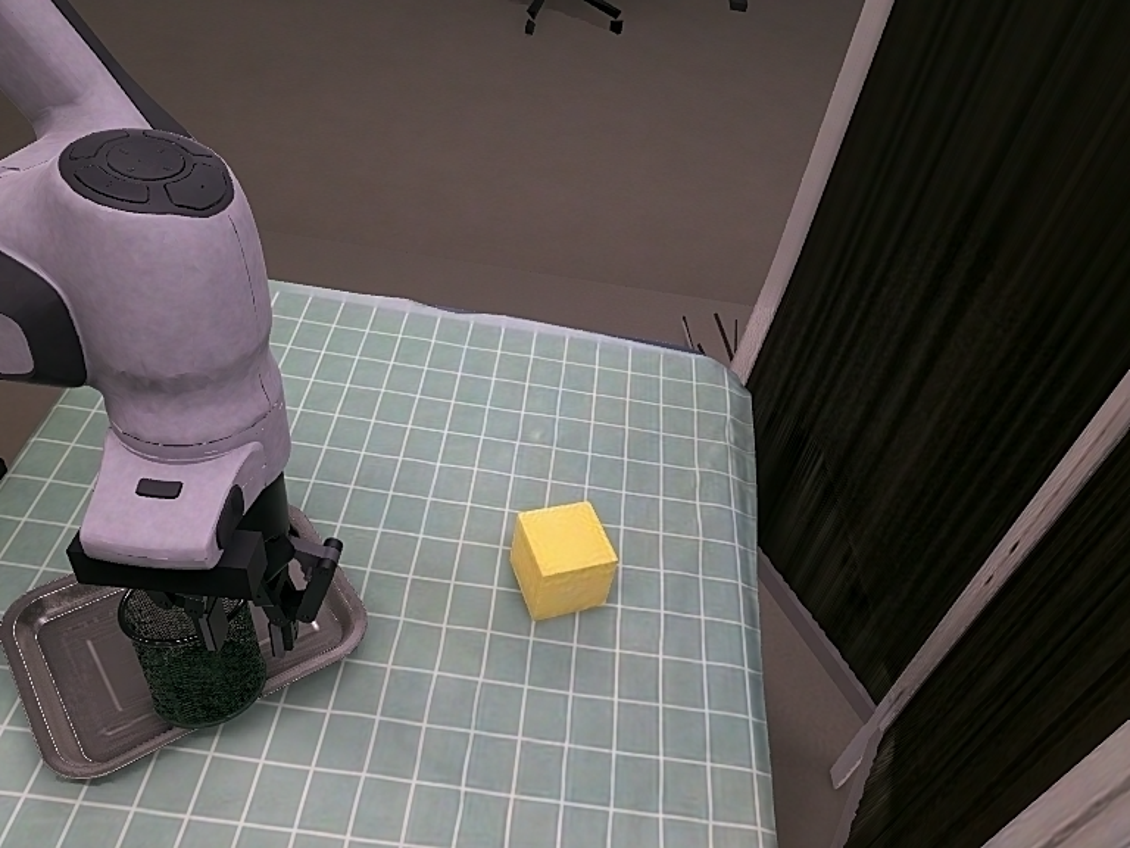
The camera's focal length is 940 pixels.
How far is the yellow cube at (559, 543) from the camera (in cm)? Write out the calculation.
Physical span ~ 9.6 cm
Edges: (551, 506), (575, 610)
Span in pixels = sqrt((575 - 551)**2 + (610 - 506)**2) = 107 px
Distance = focal length * physical span / span in pixels = 940 * 9.6 / 107 = 84.3 cm
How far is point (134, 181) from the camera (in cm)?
39.8
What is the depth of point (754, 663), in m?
0.844
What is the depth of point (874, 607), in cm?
138.4
